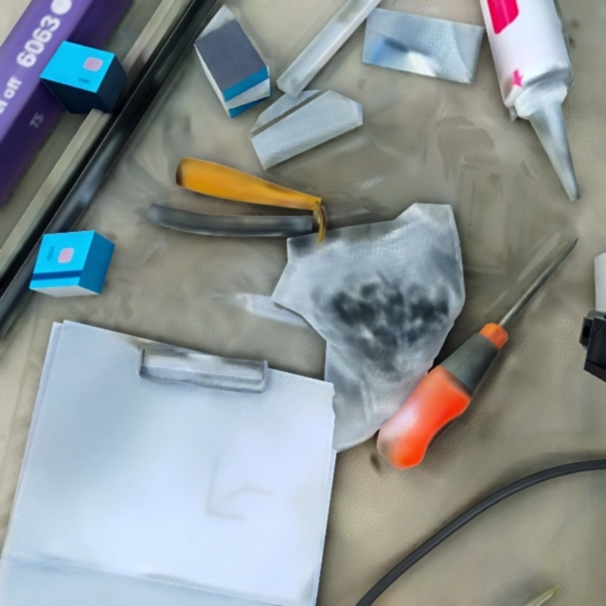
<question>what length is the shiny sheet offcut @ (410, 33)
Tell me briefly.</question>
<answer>around 9.7 centimeters</answer>
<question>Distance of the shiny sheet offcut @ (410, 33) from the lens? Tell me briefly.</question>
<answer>36.0 centimeters or so.</answer>
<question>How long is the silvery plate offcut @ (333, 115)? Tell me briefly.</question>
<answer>I'd guess 9.4 centimeters.</answer>
